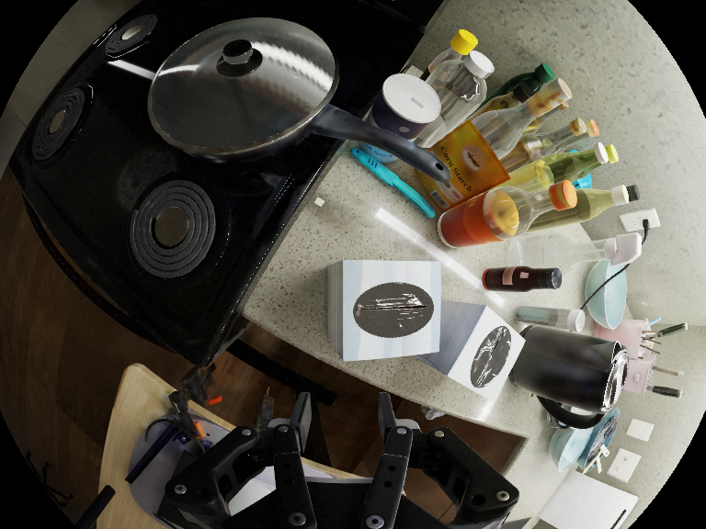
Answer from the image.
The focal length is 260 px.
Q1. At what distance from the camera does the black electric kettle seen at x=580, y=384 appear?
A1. Roughly 29.0 cm.

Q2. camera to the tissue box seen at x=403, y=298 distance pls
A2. Somewhere near 28.9 cm.

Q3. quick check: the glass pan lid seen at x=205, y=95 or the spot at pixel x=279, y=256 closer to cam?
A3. Looks like the glass pan lid seen at x=205, y=95.

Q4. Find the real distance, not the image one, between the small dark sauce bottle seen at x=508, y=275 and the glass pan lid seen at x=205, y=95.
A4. Just about 52.0 cm.

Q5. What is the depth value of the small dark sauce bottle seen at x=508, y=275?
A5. I'd say 39.2 cm.

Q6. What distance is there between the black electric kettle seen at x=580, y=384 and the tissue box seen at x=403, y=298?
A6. My estimate is 36.2 cm.

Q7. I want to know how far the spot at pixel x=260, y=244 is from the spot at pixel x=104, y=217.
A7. It's about 28.2 cm.

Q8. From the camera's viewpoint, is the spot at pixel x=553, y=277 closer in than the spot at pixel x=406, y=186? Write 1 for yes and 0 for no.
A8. 1

